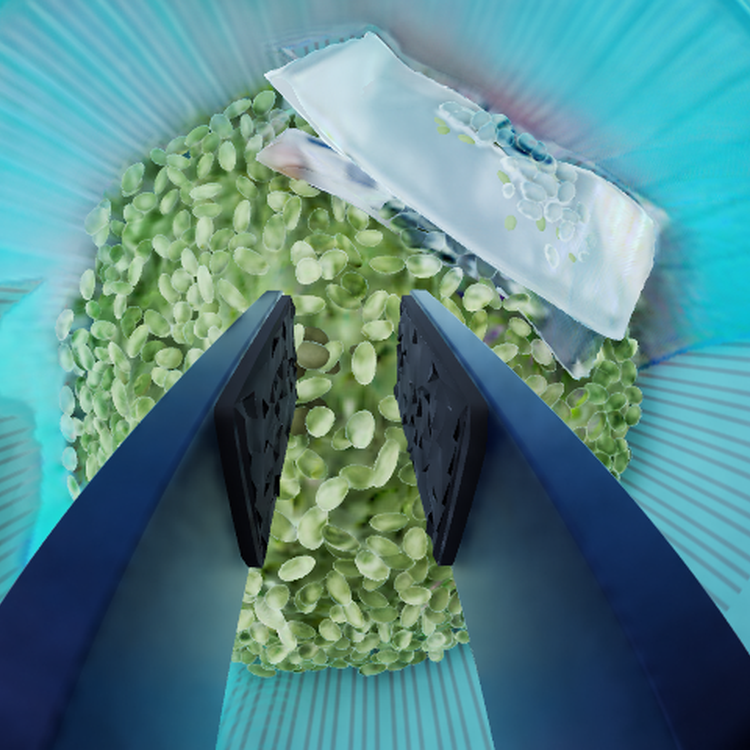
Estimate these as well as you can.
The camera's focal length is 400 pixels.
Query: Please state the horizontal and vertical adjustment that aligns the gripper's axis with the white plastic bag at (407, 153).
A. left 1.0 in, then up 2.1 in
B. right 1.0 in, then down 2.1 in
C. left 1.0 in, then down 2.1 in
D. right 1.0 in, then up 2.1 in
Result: D
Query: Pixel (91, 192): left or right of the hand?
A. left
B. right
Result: A
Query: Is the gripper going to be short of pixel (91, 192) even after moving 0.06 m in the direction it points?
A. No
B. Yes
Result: B
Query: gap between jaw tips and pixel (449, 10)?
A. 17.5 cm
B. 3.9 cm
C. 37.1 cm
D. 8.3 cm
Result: A
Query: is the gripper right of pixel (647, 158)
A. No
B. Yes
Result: A
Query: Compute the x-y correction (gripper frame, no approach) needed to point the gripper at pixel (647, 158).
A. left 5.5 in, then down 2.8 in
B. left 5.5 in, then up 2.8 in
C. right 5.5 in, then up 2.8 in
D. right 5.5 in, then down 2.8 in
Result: C
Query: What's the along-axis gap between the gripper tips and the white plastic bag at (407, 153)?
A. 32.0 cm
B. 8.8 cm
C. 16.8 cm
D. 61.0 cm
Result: B
